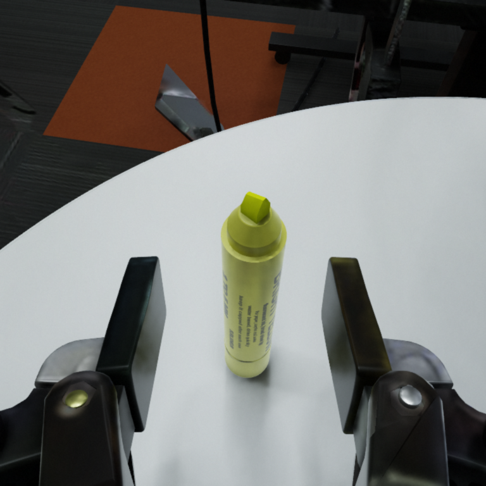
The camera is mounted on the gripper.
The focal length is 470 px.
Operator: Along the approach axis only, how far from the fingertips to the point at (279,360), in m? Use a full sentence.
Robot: Counting only the direction the gripper points, the point at (279,360) is ahead of the jaw tips by 0.031 meters.
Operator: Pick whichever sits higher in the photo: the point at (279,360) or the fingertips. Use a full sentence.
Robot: In the photo, the fingertips appear higher than the point at (279,360).
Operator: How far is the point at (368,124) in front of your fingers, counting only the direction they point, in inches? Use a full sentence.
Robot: The approach-axis offset between the TCP and the point at (368,124) is 6.1 inches.
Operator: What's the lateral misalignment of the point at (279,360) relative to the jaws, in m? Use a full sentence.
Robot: The sideways correction needed to align the end effector with the point at (279,360) is 0.015 meters right.
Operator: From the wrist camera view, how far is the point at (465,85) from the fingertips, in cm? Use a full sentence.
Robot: The point at (465,85) sits 41.2 centimeters from the gripper's fingertips.
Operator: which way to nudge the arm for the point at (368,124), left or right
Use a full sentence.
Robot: Aligning the TCP with the point at (368,124) requires a shift to the right.
